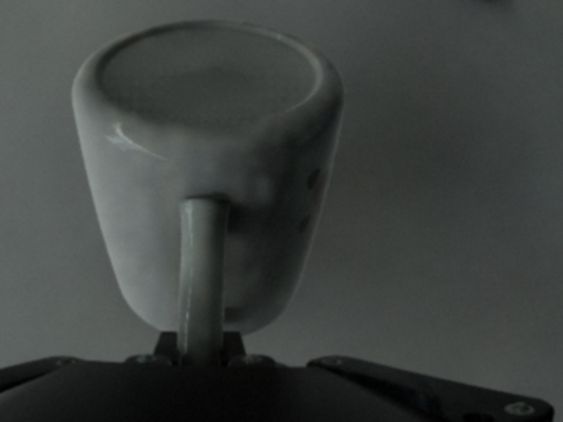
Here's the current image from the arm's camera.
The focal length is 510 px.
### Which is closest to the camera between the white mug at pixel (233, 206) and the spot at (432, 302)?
the white mug at pixel (233, 206)

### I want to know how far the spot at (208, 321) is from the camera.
about 13.5 cm

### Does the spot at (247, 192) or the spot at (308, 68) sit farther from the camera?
the spot at (308, 68)

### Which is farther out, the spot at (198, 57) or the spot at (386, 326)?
the spot at (386, 326)

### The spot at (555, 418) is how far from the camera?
about 31.2 cm

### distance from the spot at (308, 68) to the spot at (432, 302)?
about 17.8 cm

